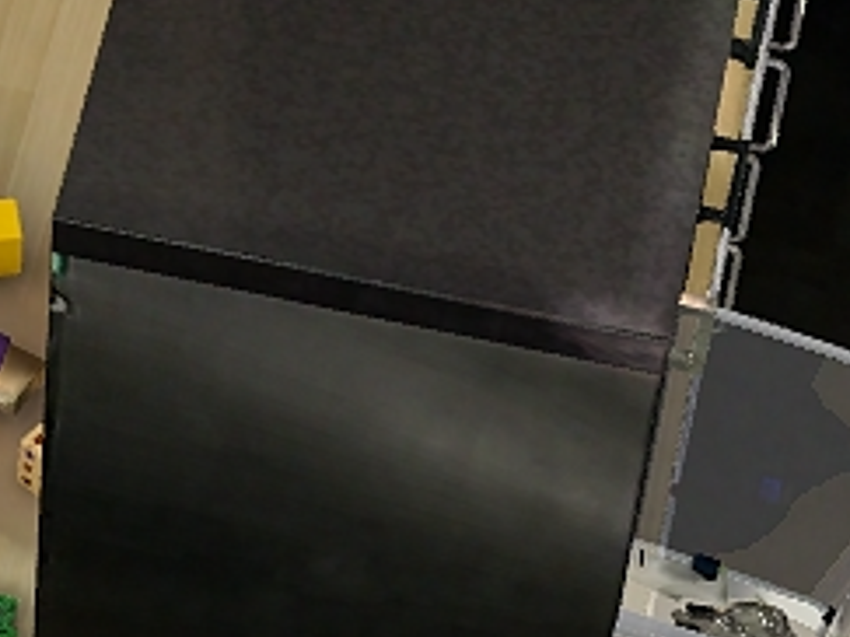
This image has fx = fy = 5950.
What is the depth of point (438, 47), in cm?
391.9
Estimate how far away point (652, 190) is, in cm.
388.5
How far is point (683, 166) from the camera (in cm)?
390.1
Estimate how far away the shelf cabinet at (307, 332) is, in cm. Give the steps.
True span ≈ 40.1 cm
Endpoints: (49, 283), (661, 400)
Span in the image = sqrt((661 - 49)^2 + (400 - 283)^2) = 623 px
Distance = focal length * true span / span in the image = 5950 * 40.1 / 623 = 383.0 cm
